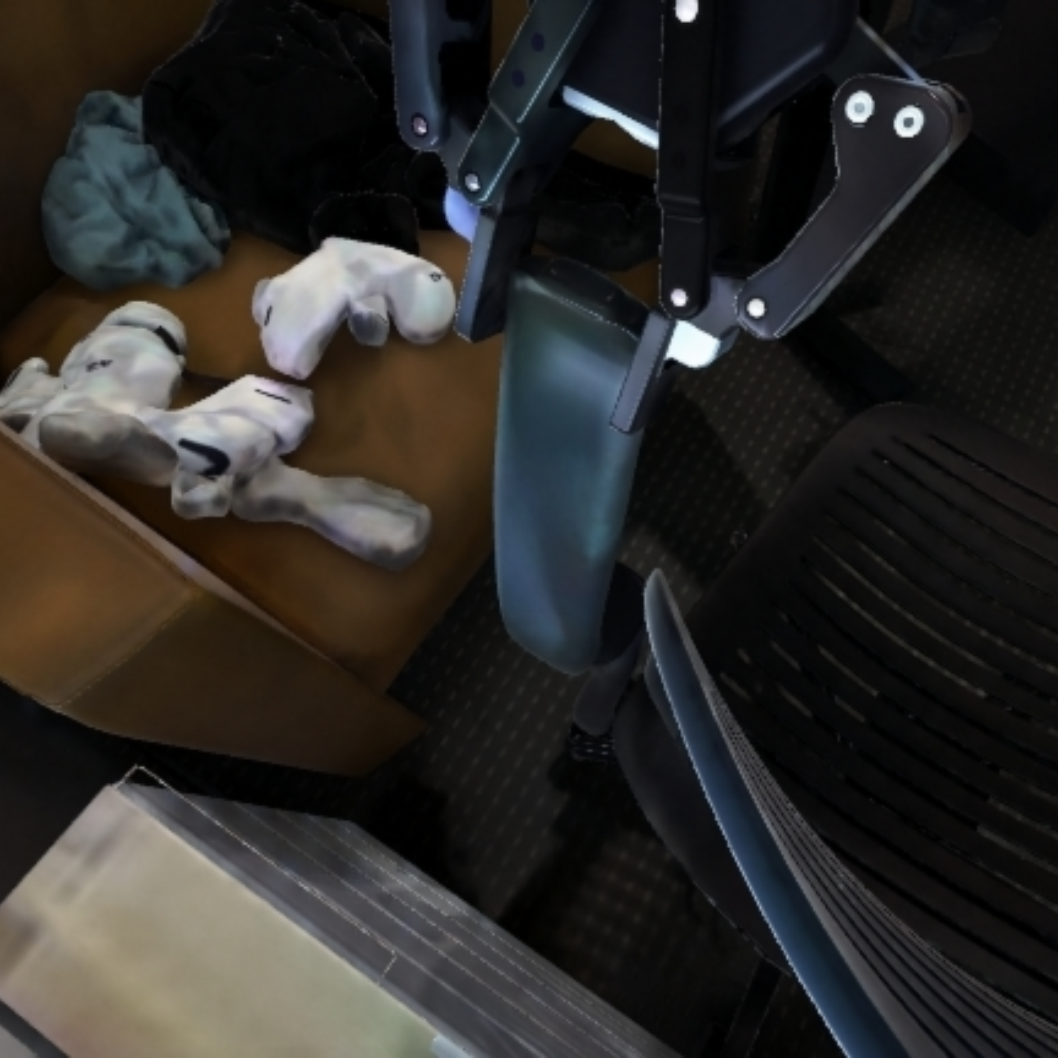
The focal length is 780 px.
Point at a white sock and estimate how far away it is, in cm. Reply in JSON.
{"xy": [302, 334], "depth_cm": 67.6}
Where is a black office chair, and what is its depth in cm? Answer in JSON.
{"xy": [873, 880], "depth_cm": 60.1}
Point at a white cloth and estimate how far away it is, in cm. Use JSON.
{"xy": [226, 422], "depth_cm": 65.5}
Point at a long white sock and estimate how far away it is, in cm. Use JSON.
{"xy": [400, 537], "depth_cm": 67.4}
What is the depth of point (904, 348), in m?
1.325
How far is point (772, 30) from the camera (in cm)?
15.4
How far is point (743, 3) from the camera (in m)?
0.155
